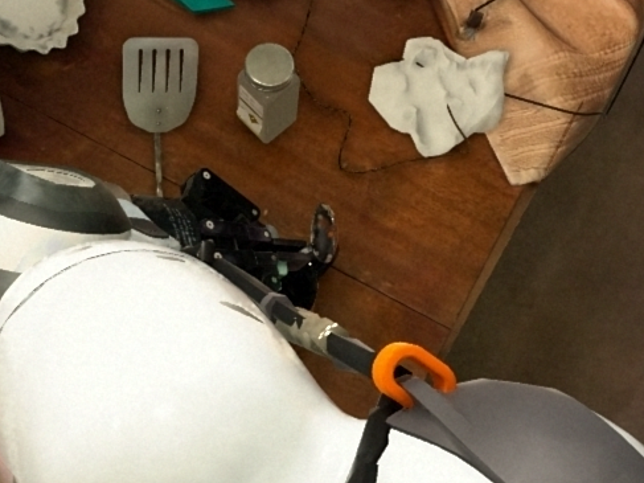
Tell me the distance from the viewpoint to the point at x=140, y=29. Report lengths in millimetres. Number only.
1160
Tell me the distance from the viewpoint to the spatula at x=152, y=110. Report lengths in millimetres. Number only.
1116
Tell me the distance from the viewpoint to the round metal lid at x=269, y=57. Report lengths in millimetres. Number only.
1038
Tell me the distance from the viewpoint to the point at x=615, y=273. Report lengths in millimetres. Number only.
1944
